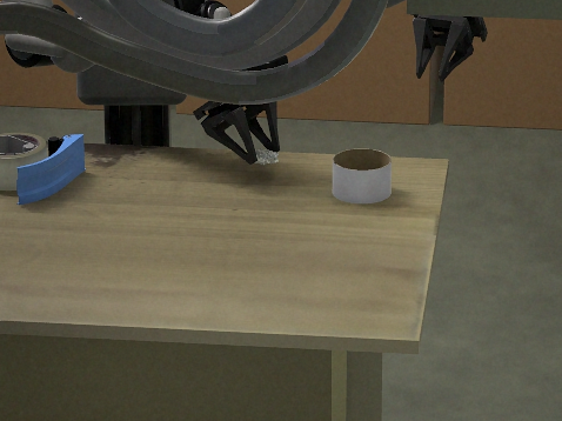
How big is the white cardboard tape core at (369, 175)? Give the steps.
Actual span ≈ 7.9 cm
Edge pixels: (333, 175), (391, 175)
Span in pixels = 391 − 333 = 58 px
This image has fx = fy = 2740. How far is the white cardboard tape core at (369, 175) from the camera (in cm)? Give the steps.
Distance = focal length × actual span / span in pixels = 2740 × 7.9 / 58 = 373.2 cm
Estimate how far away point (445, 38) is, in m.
3.807
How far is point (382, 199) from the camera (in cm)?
369.0
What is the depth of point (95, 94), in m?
4.165
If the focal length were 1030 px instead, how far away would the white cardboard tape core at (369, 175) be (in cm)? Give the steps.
Distance = focal length × actual span / span in pixels = 1030 × 7.9 / 58 = 140.3 cm
